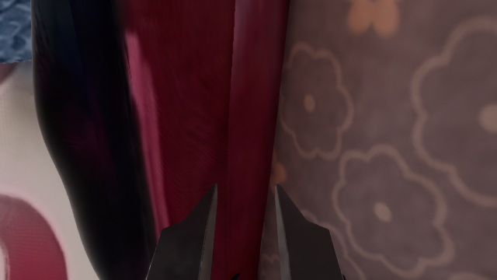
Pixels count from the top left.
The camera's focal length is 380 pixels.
1. Tell me the distance from the viewpoint to the dark folded cloth at x=99, y=181. I need it in cm. No need to be exact. Use a full sentence.
The dark folded cloth at x=99, y=181 sits 19 cm from the camera.
2. You're looking through the wrist camera. How would you move to aim straight at the spot at pixel x=67, y=8 (cm)? No need to be exact. Use a full sentence.
The sideways and vertical offset from the gripper's axis to the spot at pixel x=67, y=8 is 7 cm to the left and 6 cm up.
3. After going 8.6 cm forward, am I still short of the spot at pixel x=67, y=8?
nope
4. Along the gripper's pointing direction, would the spot at pixel x=255, y=31 lie beyond a 1 cm advance?
yep
